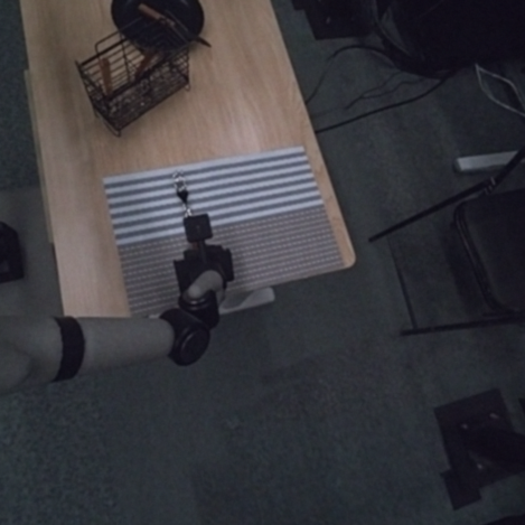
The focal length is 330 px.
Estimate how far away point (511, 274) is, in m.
0.980
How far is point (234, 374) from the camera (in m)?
1.213
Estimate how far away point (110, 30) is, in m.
0.782
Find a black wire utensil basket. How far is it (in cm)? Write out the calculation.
Location: (101, 111)
Endpoints: (90, 101), (188, 37)
Span in the image = √((188 - 90)² + (101 - 37)²) = 117 px
True span ≈ 23.5 cm
Depth = focal length · true span / span in the image = 330 · 23.5 / 117 = 66.3 cm
